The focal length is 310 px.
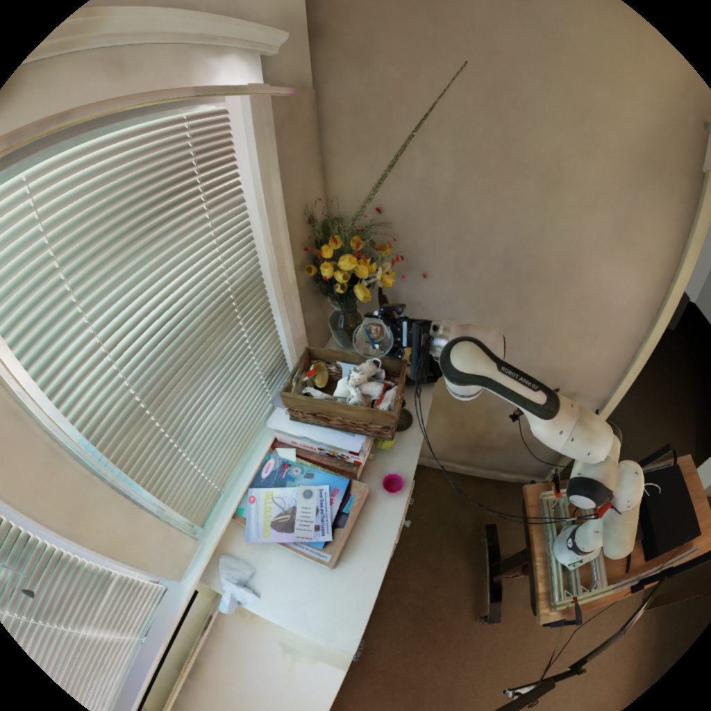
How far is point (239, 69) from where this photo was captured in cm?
40.7

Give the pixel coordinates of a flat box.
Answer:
[358,498]

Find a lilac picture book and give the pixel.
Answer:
[265,503]

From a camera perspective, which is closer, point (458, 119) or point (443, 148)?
point (458, 119)

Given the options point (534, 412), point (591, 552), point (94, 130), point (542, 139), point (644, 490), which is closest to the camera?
point (94, 130)

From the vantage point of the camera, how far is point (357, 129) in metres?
0.770

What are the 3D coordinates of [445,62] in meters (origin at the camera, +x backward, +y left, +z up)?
(-0.540, -0.248, 0.808)

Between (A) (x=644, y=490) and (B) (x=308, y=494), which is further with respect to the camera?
(A) (x=644, y=490)

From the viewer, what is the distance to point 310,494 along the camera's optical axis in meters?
0.732

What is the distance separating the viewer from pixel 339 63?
0.621 metres

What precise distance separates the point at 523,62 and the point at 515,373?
0.838m

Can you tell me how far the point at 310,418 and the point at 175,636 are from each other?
29.62 inches

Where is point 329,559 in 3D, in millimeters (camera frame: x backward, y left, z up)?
(-611, 62, -482)

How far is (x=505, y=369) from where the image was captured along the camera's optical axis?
1.709 feet

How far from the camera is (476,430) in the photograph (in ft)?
5.061

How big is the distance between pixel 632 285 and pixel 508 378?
78.2 centimetres

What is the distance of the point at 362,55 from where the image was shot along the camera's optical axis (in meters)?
0.588

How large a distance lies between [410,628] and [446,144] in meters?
2.134

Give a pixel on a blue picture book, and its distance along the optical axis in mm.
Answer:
(271, 471), 789 mm

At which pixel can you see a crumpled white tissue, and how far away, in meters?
(239, 569), 0.609 meters

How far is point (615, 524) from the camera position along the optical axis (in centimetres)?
50.8

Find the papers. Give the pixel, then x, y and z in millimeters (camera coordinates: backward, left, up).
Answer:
(280, 416), at (-853, 215, -175)
